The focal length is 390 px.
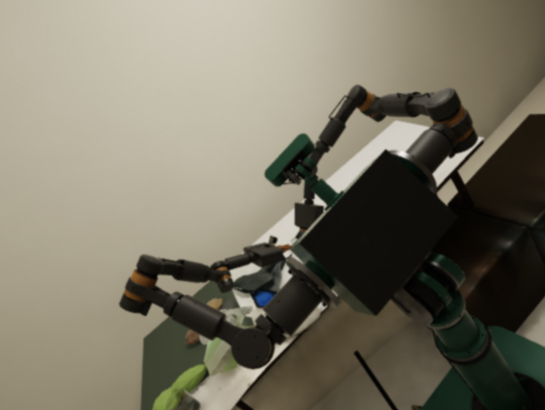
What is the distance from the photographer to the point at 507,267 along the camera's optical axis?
1.532m

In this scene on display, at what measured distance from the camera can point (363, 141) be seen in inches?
91.81

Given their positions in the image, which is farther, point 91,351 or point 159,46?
point 91,351

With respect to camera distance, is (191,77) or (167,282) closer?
(191,77)

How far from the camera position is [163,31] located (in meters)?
1.808

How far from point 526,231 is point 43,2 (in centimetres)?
213.8

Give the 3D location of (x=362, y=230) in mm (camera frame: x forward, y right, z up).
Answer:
(901, 210, -59)

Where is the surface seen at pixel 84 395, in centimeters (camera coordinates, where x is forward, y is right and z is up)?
(198.9, -94.5, -96.2)

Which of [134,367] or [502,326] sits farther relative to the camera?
[134,367]

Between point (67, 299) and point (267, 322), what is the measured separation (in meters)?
1.375

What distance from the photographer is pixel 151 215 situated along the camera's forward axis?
6.378ft

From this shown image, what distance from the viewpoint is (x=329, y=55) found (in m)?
2.141

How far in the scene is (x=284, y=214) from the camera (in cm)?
222.4

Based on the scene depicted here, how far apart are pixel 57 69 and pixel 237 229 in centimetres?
108.3

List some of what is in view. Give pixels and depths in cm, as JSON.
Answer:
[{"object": "drinking glass", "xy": [173, 407], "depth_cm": 135.2}]

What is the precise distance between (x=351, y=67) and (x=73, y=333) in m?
1.993

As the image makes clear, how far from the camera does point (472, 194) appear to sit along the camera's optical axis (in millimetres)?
1877

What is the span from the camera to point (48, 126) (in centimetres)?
171.1
